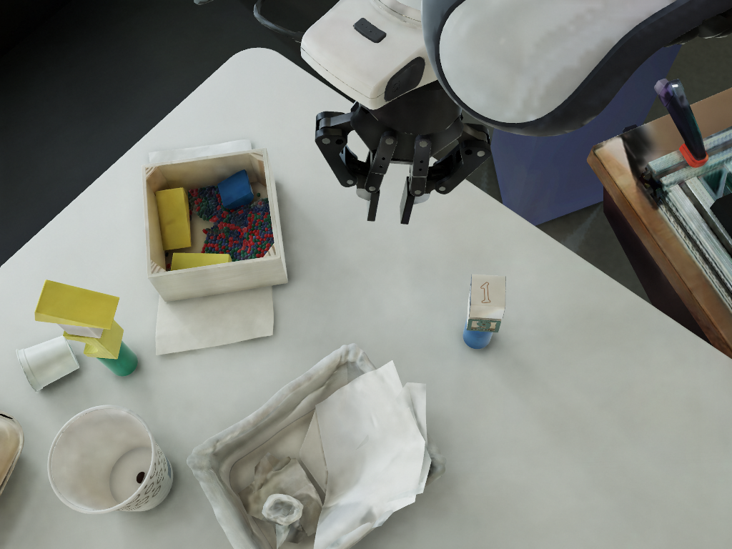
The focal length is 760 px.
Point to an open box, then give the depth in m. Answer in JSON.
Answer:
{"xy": [216, 224], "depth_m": 0.828}

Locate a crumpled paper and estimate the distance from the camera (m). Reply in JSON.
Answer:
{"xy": [281, 490], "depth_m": 0.690}

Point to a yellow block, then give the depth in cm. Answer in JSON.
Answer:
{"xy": [170, 209], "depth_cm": 81.9}

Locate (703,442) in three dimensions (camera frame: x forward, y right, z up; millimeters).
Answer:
(733, 324, -161)

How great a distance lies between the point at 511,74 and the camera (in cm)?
33.1

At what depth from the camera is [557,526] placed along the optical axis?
706 millimetres

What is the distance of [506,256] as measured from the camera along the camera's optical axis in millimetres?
816

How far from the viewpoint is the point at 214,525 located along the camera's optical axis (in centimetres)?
71.4

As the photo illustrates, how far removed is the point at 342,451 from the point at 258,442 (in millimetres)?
81

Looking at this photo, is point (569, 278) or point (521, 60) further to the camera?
point (569, 278)

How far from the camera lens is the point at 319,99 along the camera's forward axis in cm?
90.4

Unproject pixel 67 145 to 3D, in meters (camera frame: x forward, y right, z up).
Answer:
(1.193, -0.466, 0.201)

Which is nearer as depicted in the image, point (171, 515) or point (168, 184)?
point (171, 515)

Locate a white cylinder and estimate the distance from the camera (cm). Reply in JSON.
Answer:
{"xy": [32, 362], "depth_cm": 73.7}

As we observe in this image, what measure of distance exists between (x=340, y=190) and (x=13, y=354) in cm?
38.4

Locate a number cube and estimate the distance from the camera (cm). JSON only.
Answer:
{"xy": [486, 323], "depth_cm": 69.9}

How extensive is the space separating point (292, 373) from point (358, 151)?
0.270m

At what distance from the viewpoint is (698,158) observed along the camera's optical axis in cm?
81.4

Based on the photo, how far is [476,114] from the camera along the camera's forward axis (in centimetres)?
36.0

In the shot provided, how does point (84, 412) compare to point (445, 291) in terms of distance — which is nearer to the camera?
point (84, 412)

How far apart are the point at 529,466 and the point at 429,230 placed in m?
0.267

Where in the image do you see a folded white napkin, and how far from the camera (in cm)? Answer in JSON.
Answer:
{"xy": [381, 478], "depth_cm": 64.7}

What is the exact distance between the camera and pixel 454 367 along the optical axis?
2.522ft
